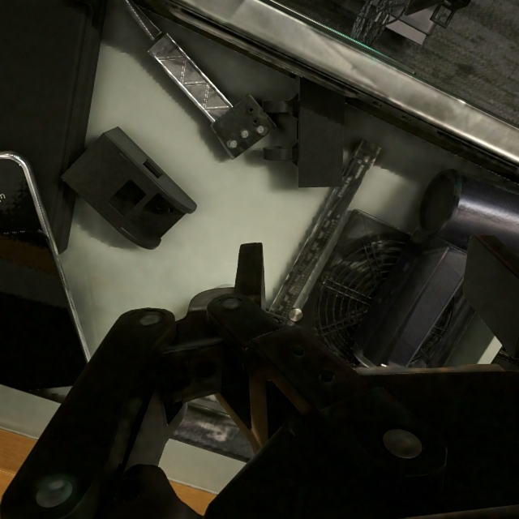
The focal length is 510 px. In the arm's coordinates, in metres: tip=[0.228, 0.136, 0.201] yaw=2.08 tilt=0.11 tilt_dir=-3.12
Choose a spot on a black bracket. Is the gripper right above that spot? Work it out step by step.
Black bracket: pixel (322, 117)
Where the gripper would land: (288, 159)
Error right in the picture ≈ 0.020 m
Error up in the picture ≈ 0.032 m
Picture right, in the arm's axes = (cos(yaw), sin(yaw)) = (cos(2.08), sin(2.08)) = (-0.487, 0.873)
Picture up, in the arm's axes = (-sin(yaw), cos(yaw)) = (-0.873, -0.487)
Move = error right * picture right + error up * picture up = 0.020 * (-0.487, 0.873) + 0.032 * (-0.873, -0.487) = (-0.038, 0.002) m
Goal = tip + move = (0.228, 0.136) + (-0.038, 0.002) = (0.190, 0.138) m
Length of the move = sqrt((-0.038)^2 + 0.002^2) = 0.038 m
Lined up (within 0.02 m)? 0.038 >= 0.02, so no
